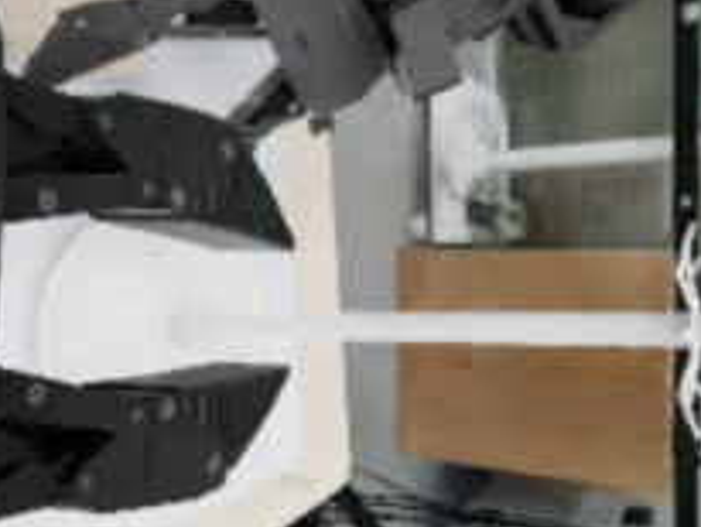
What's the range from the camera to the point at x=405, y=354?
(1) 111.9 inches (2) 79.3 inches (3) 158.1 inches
(2) 79.3 inches
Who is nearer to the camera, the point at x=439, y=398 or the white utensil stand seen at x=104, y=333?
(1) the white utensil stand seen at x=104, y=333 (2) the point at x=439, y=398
(1) the white utensil stand seen at x=104, y=333
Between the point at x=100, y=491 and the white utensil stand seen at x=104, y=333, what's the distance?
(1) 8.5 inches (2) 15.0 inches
(2) 15.0 inches
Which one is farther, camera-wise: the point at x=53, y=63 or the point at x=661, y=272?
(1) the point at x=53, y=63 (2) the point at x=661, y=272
(2) the point at x=661, y=272
